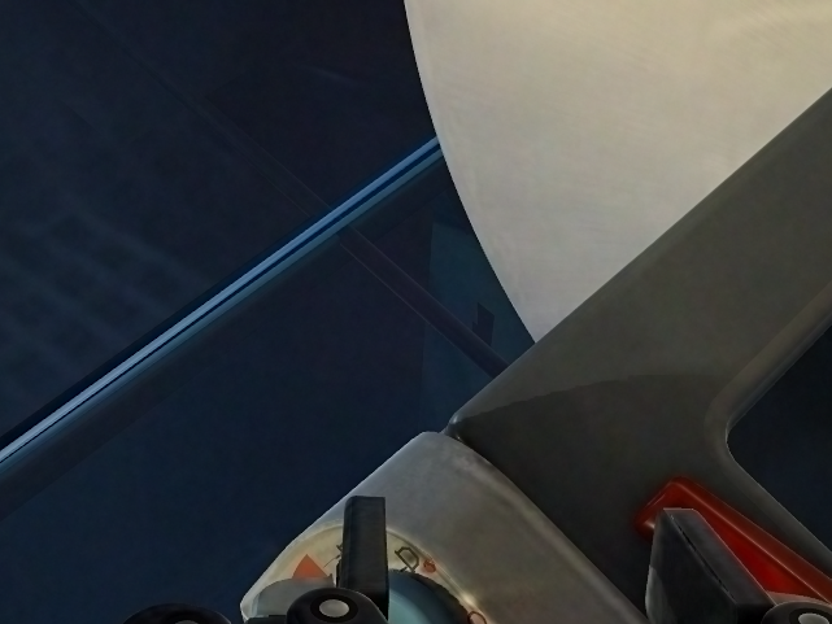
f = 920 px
Operator: left or right for the surface at [791, 335]
Robot: right
Operator: left or right for the surface at [810, 566]
Robot: right
Operator: left or right for the surface at [596, 611]
Robot: right
